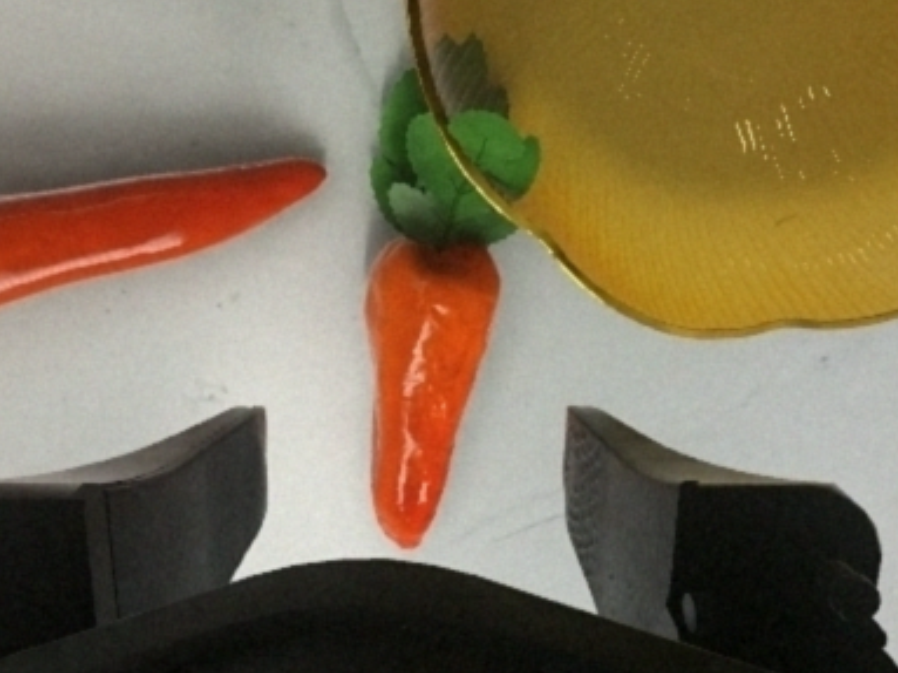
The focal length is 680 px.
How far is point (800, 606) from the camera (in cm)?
8.2
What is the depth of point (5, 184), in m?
0.20
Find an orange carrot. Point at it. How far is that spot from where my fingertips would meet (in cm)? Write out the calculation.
Where the fingertips would meet: pixel (413, 458), depth: about 15.2 cm
Orange carrot: pixel (434, 254), depth: about 21.2 cm
Forward = object depth - fingertip depth = 21.2 - 15.2 = 6.0 cm
Right of the fingertips: about 0.4 cm
Down from the fingertips: about -4.8 cm
Distance = sqrt(forward^2 + right^2 + down^2) = sqrt(6.0^2 + 0.4^2 + (-4.8)^2) = 7.7 cm
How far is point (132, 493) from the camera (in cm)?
8.7
